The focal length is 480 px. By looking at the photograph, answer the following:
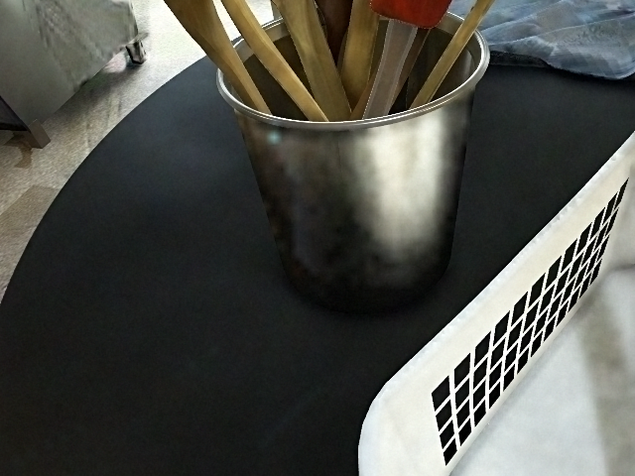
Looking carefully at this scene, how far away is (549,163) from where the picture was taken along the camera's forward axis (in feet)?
1.359

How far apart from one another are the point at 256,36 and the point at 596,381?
26.0 centimetres

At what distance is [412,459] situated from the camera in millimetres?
206

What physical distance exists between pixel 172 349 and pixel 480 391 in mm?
203

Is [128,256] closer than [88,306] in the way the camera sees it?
No

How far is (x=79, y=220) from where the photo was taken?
44.5cm

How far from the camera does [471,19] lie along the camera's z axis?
0.236 m

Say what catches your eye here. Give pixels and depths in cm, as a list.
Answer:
- wooden utensil (214, 37): 22.0 cm
- white plastic basket (588, 411): 26.5 cm

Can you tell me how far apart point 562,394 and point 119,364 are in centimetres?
28.1

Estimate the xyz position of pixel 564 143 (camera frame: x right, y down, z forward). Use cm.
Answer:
(22.1, -8.5, 43.0)

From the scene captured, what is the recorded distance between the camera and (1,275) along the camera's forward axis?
4.988 ft

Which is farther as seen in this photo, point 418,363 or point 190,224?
point 190,224

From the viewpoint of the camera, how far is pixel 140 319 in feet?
1.161

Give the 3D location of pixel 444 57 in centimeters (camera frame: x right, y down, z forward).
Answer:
(6.7, -9.5, 25.1)

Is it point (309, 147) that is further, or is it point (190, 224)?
point (190, 224)

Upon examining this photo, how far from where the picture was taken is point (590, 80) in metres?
0.494

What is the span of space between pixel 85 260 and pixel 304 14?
26.9 cm

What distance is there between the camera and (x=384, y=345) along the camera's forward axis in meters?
0.312
